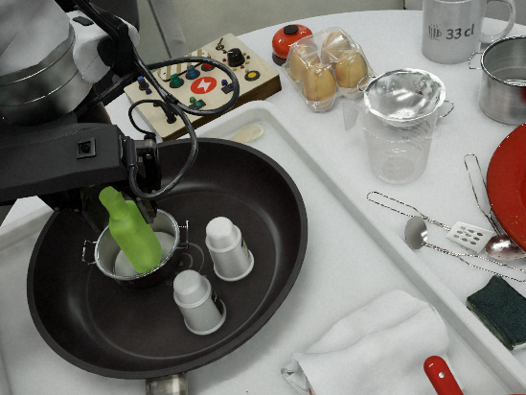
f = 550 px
- the red-handled utensil at (449, 387) z distance from camera: 425 mm
- grip width for the shaker at (194, 294): 38 mm
- distance between the shaker at (194, 294) and the red-handled utensil at (449, 387): 243 mm
